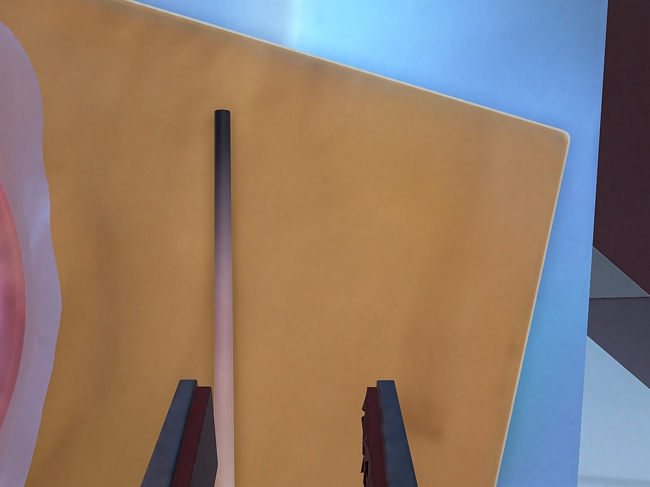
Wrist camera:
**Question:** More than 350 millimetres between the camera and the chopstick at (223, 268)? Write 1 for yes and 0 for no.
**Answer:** 0

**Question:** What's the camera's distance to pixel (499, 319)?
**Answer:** approximately 239 millimetres

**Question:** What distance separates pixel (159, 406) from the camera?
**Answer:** approximately 221 millimetres

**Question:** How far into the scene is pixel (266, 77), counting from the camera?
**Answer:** approximately 234 millimetres

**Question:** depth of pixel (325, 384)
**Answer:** approximately 229 millimetres

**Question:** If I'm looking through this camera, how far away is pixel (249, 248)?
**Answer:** approximately 229 millimetres

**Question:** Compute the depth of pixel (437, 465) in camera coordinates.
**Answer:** approximately 232 millimetres

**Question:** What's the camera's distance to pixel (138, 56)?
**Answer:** approximately 229 millimetres

